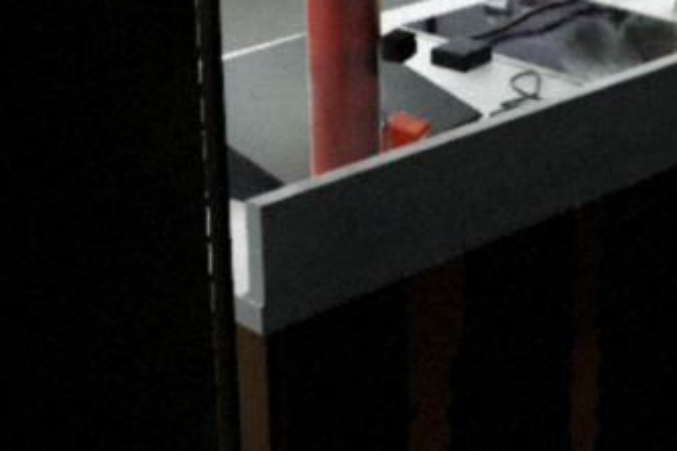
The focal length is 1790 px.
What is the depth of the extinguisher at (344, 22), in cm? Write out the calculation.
True span: about 7.7 cm
Edge pixels: (305, 24), (381, 21)
Span in the image = sqrt((381 - 305)^2 + (24 - 21)^2) = 76 px
Distance from the camera = focal length * true span / span in the image = 1790 * 7.7 / 76 = 181.4 cm
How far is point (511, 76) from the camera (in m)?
2.323
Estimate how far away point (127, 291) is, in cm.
156.2
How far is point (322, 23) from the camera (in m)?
1.761
